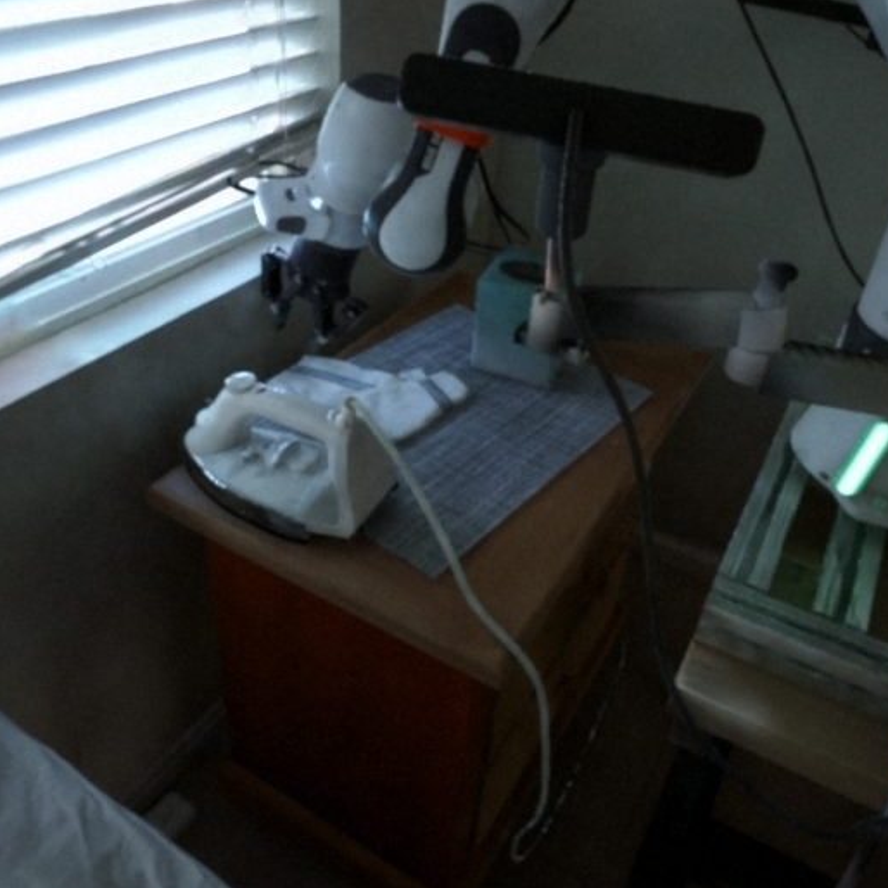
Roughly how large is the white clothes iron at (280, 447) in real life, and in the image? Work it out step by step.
Actual size ~ 20.0 cm
Opposite edges: (211, 399), (374, 512)
Size in pixels = sqrt((374 - 211)**2 + (512 - 399)**2) = 198 px
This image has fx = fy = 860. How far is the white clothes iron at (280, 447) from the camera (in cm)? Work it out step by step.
Distance = focal length * actual size / size in pixels = 860 * 20.0 / 198 = 86.9 cm
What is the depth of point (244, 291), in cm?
105.6
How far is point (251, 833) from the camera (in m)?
1.215
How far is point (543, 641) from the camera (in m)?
1.004
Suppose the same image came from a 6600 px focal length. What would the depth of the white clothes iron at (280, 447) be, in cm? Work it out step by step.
Distance = focal length * actual size / size in pixels = 6600 * 20.0 / 198 = 666.7 cm
